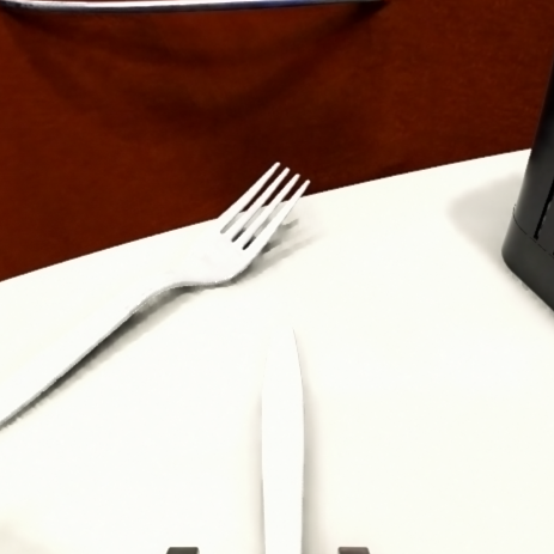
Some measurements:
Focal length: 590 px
1. I'd like the distance from the camera to the point at (308, 413). [millimeters] Tell me briefly.
177 mm from the camera.
2. What distance is the point at (351, 521) from the camera at? [millimeters] Tell me briefly.
It's about 153 mm away.
3. Camera-to-point at (200, 162) range? [millimeters] Tell me briefly.
Looks like 564 mm.
4. How far back from the lens is the point at (515, 419)? [millimeters] Tell me briefly.
Roughly 174 mm from the viewpoint.
5. In this picture, how far from the camera is the point at (541, 323)? [millimeters] Tell me briefly.
The depth is 200 mm.
6. So how far away from us is the point at (253, 419) in this picture? [millimeters] Tell me briefly.
It's about 176 mm away.
7. Next, the distance between the point at (521, 482) and the point at (541, 323). [millimeters] Tell me briefly.
They're about 65 mm apart.
